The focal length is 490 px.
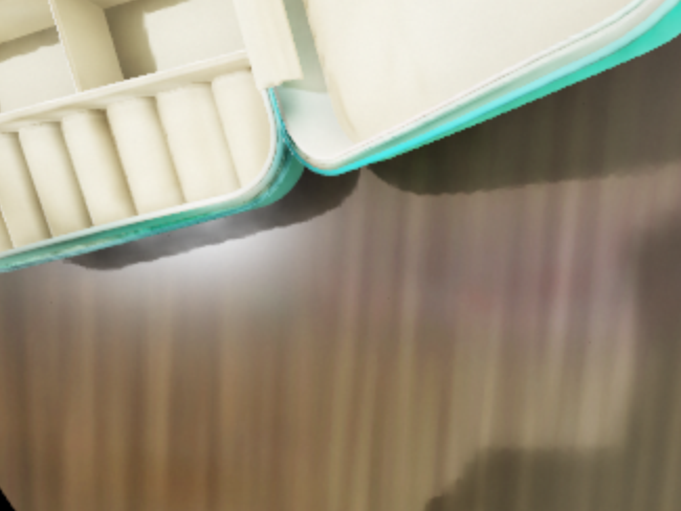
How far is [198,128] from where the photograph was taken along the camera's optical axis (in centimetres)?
13.3

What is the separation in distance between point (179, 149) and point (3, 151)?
0.04 meters

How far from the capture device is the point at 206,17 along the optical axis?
0.15 meters

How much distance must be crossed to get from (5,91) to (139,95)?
0.05 m

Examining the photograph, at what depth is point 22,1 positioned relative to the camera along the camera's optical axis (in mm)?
140

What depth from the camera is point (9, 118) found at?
0.14 metres

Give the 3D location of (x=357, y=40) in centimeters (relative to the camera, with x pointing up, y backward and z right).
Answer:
(4.9, -11.2, 0.7)

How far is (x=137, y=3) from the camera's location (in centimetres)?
15.1

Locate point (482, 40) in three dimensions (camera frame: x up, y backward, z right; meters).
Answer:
(0.039, -0.084, 0.028)

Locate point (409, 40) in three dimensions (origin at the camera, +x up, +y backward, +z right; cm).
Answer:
(4.4, -9.9, 1.7)

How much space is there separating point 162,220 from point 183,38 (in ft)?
0.18

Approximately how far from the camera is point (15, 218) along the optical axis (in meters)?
0.14

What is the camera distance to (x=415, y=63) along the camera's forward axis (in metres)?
0.10

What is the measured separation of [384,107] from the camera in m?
0.11

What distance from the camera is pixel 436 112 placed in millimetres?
80
